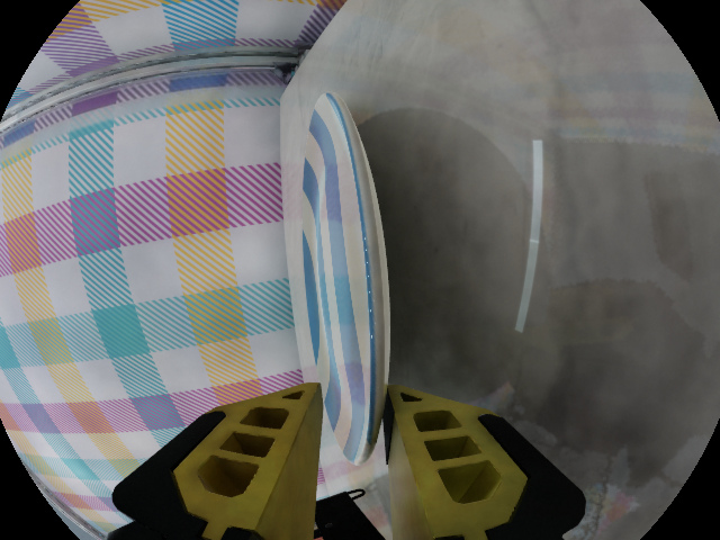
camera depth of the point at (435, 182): 9 cm
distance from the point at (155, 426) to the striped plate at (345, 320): 53 cm
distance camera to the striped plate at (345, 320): 12 cm
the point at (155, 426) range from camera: 35 cm
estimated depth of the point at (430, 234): 10 cm
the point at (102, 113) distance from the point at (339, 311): 44 cm
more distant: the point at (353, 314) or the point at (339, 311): the point at (339, 311)
